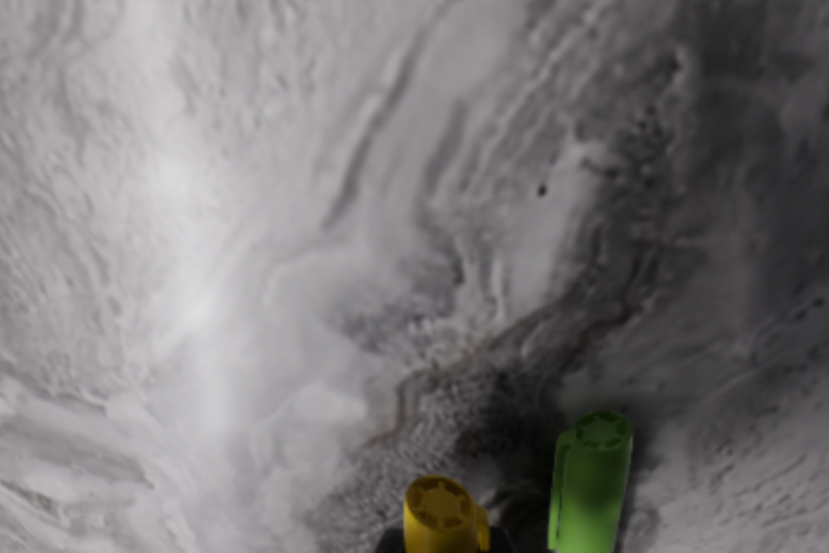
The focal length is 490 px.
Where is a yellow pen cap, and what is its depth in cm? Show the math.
Position in the image: (428, 508)
Opposite edges: (403, 513), (486, 513)
Apparent size = 486 - 403 = 83 px
True size ≈ 1.4 cm
Distance from the camera = focal length * true size / apparent size = 490 * 1.4 / 83 = 8.3 cm
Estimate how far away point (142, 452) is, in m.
0.11
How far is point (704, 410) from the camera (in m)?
0.10
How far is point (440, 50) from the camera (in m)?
0.08
